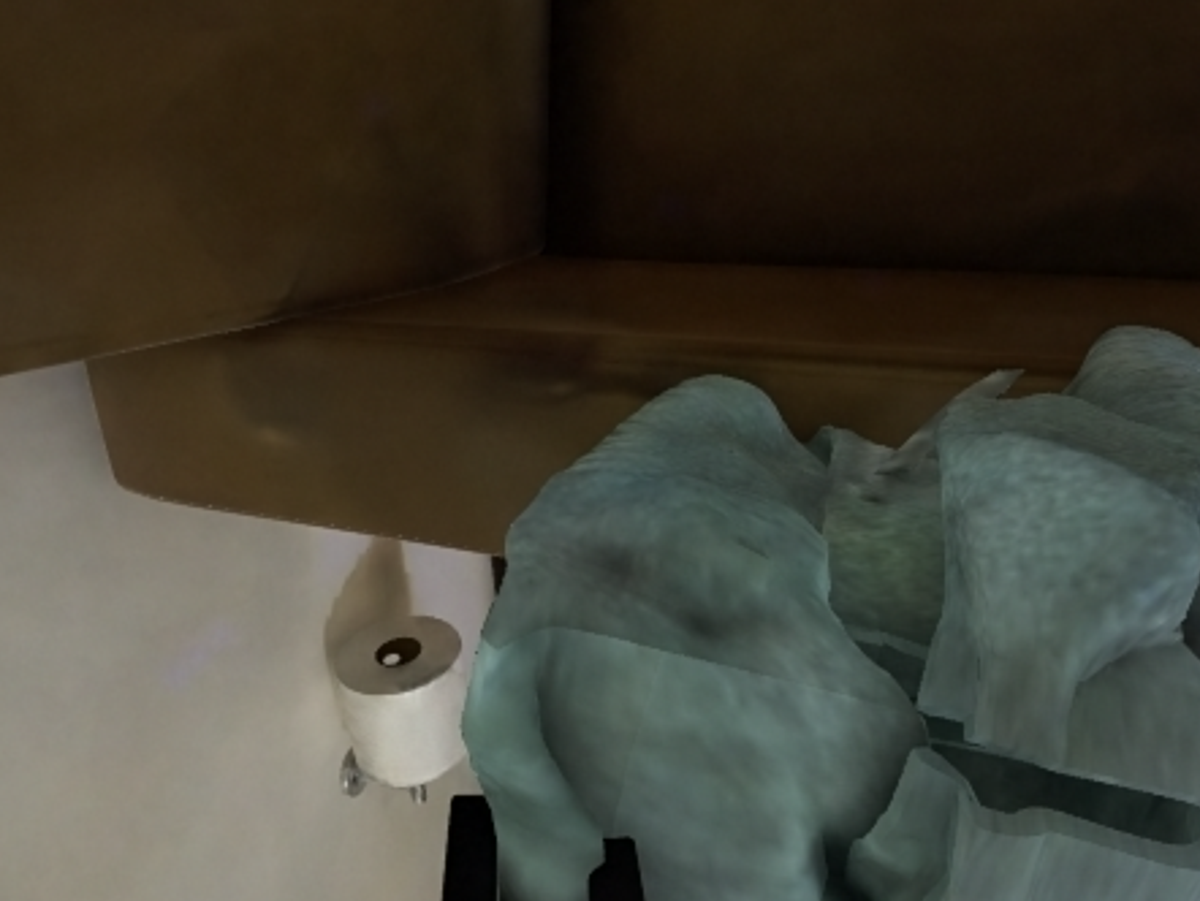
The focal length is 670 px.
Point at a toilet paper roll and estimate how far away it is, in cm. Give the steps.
Pixel: (424, 739)
Edges: (390, 618), (423, 783)
Size in the image = sqrt((423 - 390)^2 + (783 - 618)^2) = 168 px
Real size: about 15.5 cm
Depth = focal length * real size / size in the image = 670 * 15.5 / 168 = 61.8 cm
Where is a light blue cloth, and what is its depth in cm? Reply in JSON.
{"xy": [902, 815], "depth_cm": 8.4}
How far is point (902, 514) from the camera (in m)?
0.14
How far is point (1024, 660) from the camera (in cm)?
7.8
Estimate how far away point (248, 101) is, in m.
0.24
